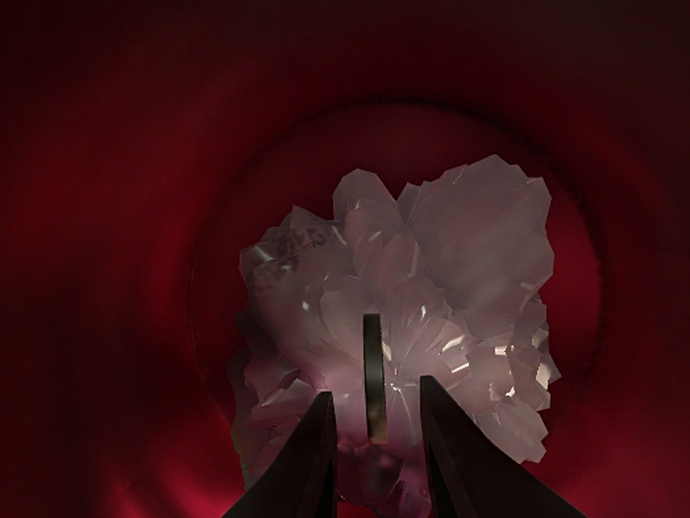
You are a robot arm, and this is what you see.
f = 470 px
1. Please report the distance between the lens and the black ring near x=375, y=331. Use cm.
Approximately 12.0 centimetres
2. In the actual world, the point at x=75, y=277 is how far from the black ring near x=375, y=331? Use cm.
Approximately 7.7 centimetres
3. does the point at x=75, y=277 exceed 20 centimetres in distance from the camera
No
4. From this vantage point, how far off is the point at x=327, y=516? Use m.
Approximately 0.096 metres
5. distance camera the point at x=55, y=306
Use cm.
Approximately 11.9 centimetres
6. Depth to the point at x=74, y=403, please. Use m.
Approximately 0.131 metres
